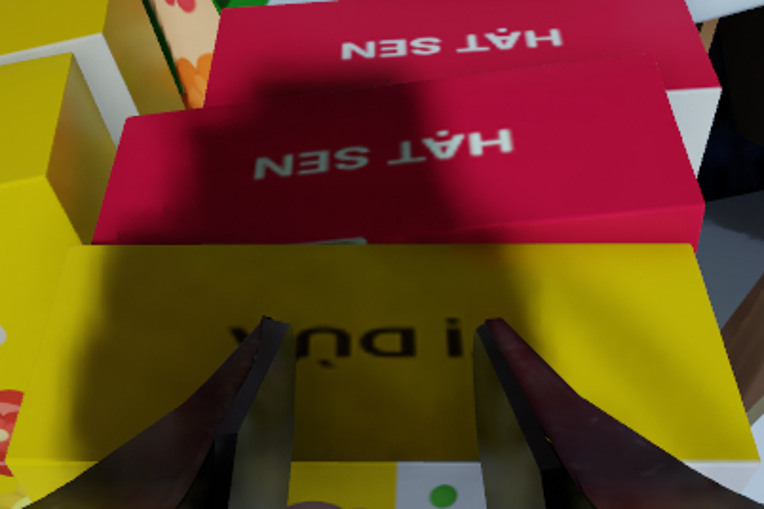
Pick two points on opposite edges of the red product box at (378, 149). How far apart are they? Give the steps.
Physical span ≈ 13.5 cm
Opposite edges: (117, 145), (687, 154)
Span in the image = √((687 - 117)² + (154 - 145)²) = 570 px
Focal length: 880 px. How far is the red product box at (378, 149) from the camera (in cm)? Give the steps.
Distance from the camera = focal length · physical span / span in the image = 880 · 13.5 / 570 = 20.8 cm
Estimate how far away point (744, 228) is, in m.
0.635
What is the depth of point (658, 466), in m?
0.086
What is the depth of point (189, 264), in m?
0.186
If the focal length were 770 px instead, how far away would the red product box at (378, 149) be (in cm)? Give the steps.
Distance from the camera = focal length · physical span / span in the image = 770 · 13.5 / 570 = 18.2 cm
